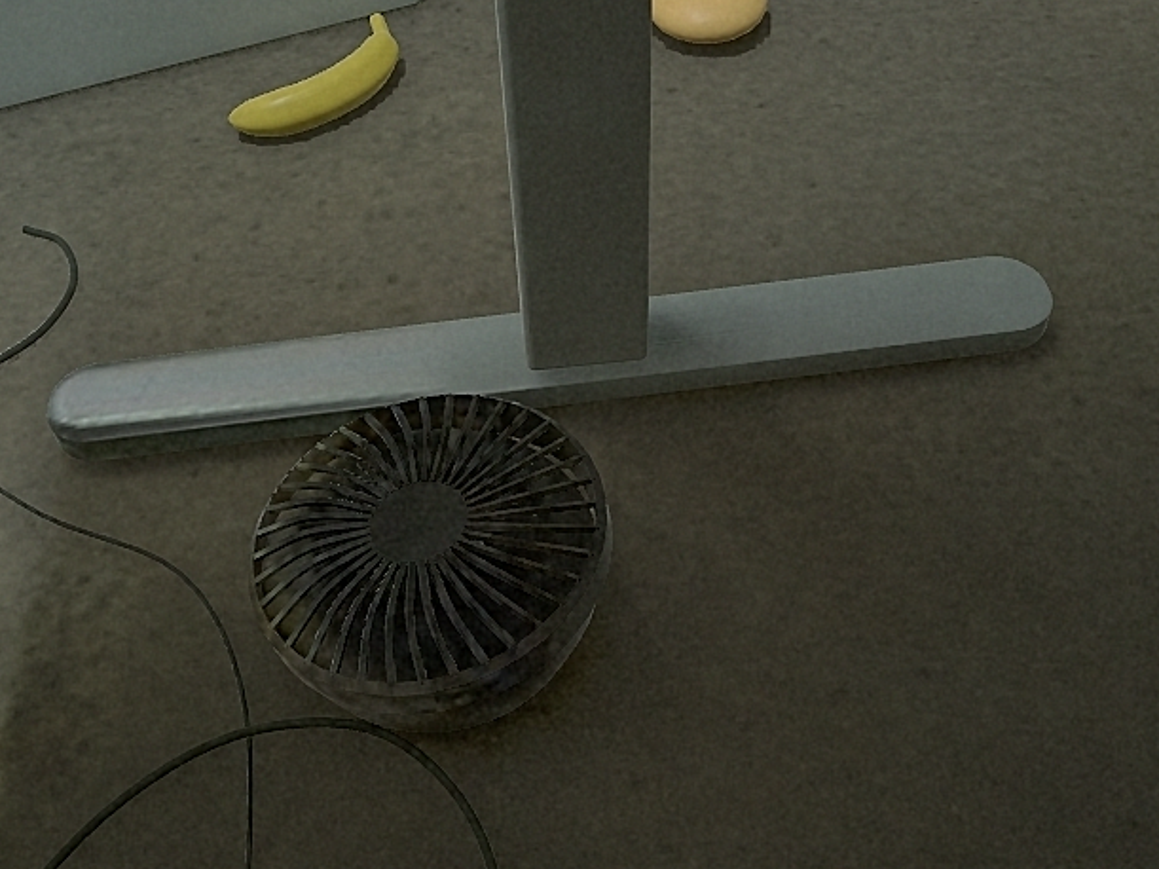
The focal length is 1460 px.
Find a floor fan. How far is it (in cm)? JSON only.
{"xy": [431, 537], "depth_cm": 80.4}
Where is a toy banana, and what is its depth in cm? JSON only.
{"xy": [355, 71], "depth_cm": 116.9}
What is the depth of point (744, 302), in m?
0.98
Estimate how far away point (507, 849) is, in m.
0.78
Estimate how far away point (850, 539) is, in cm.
89.4
